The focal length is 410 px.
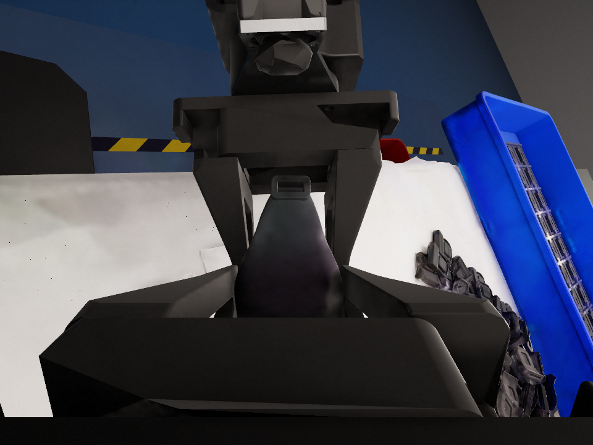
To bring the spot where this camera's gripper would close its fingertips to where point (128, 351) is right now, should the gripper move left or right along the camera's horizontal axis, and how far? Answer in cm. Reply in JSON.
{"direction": "left", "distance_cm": 2.6}

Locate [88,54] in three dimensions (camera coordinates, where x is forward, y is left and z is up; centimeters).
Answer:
(126.1, 65.2, 52.7)

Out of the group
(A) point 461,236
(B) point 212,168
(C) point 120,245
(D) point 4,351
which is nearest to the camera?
(B) point 212,168

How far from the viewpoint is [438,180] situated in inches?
27.35

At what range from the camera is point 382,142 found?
1.917 meters

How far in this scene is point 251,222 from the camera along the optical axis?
8.63 inches

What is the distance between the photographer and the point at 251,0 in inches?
4.39

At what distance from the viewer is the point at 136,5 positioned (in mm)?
1459

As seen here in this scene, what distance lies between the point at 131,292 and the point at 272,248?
0.172ft

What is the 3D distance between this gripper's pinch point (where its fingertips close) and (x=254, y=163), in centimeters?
6.0

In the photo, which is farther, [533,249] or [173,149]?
[173,149]

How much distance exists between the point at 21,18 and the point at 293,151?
4.532ft

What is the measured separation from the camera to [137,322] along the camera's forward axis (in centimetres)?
7.4

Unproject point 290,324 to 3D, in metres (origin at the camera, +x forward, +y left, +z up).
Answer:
(0.074, 0.001, -0.019)

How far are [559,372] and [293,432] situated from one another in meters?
0.790

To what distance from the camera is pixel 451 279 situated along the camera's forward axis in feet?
1.956

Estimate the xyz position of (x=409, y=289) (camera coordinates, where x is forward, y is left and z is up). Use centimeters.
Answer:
(9.7, -2.7, -1.6)

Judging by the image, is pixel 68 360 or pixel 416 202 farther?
pixel 416 202

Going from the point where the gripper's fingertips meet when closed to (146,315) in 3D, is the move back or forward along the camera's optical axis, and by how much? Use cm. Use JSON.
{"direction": "back", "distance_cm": 8.1}

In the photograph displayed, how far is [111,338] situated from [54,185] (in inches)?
10.32

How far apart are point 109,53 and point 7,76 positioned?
52.2 centimetres

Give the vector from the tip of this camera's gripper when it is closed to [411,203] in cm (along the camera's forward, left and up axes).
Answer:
(45.3, -17.5, 5.2)

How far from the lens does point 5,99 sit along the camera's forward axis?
2.728 feet

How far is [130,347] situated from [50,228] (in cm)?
24.9

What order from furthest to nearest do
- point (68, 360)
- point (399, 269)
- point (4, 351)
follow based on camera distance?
1. point (399, 269)
2. point (4, 351)
3. point (68, 360)

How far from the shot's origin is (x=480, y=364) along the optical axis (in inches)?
3.22

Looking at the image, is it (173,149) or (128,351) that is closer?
(128,351)
